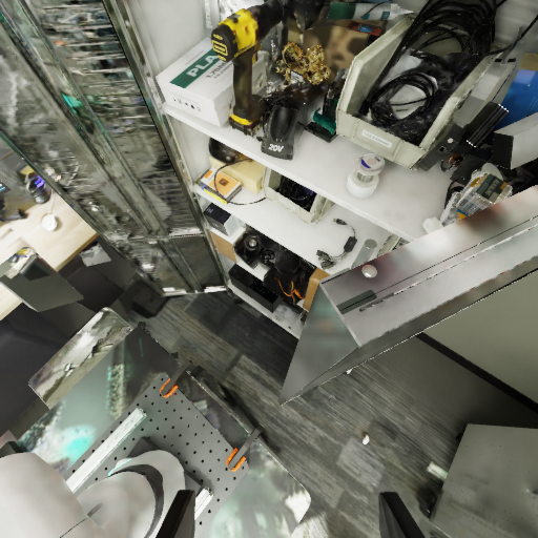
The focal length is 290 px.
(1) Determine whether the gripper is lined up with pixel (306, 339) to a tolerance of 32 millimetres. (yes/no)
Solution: no
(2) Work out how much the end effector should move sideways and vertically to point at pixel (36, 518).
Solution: left 248 millimetres, down 137 millimetres
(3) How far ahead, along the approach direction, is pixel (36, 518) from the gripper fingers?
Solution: 160 millimetres
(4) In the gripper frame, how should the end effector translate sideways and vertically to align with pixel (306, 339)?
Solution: right 14 millimetres, up 70 millimetres
